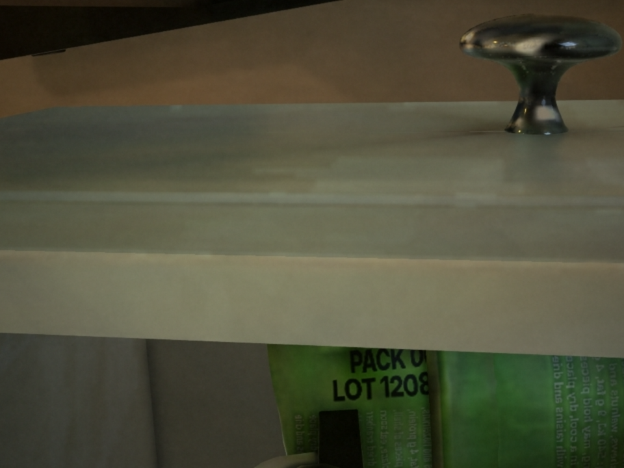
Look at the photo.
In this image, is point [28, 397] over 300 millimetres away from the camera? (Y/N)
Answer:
N.
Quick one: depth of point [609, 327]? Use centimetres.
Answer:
Roughly 9.4 centimetres.
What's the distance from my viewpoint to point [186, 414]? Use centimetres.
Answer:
Close to 24.9 centimetres.
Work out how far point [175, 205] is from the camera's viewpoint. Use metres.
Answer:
Somewhere near 0.112 metres.
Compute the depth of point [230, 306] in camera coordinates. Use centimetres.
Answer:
Maybe 10.2 centimetres.
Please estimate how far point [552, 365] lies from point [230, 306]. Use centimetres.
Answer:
Estimated: 7.3 centimetres.
